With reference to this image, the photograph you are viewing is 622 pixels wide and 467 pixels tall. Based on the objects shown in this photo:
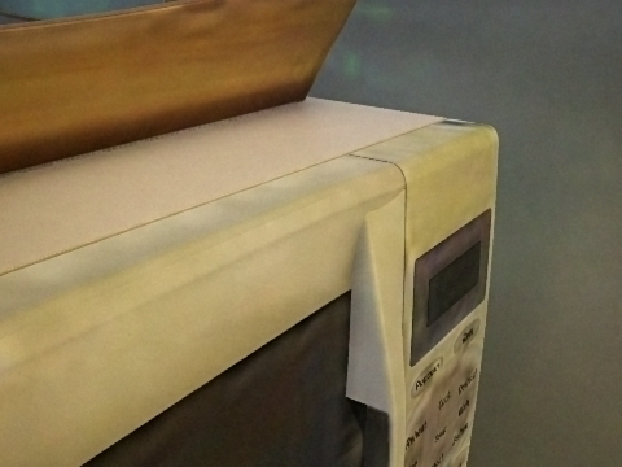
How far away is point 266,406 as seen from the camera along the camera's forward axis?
203mm

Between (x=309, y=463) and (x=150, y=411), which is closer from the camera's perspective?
(x=150, y=411)

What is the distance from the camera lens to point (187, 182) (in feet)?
0.696

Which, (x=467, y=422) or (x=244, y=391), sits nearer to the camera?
(x=244, y=391)

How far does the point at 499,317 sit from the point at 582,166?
0.350ft

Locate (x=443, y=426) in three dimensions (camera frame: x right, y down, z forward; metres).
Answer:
(0.056, 0.081, 0.318)

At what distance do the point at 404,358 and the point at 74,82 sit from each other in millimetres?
144

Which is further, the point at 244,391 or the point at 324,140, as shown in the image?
the point at 324,140

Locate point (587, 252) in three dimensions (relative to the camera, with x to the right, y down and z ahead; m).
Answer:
(0.157, 0.011, 0.435)

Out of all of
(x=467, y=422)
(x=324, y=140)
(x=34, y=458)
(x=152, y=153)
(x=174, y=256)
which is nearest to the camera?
(x=34, y=458)

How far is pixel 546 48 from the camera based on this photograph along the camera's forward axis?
0.417 meters

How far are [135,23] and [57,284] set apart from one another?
4.18 inches

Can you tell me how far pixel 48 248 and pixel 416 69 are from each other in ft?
1.102

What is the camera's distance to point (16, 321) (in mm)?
129

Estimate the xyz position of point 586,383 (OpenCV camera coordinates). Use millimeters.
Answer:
(164, 89, 456)

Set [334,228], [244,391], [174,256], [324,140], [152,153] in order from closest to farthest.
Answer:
[174,256], [244,391], [334,228], [152,153], [324,140]

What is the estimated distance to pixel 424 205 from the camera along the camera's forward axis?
0.853 ft

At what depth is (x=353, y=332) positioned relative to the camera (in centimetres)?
23.9

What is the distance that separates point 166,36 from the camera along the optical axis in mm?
236

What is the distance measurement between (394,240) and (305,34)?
0.372ft

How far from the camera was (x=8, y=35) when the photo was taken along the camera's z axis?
0.183 m

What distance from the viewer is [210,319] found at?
0.571ft
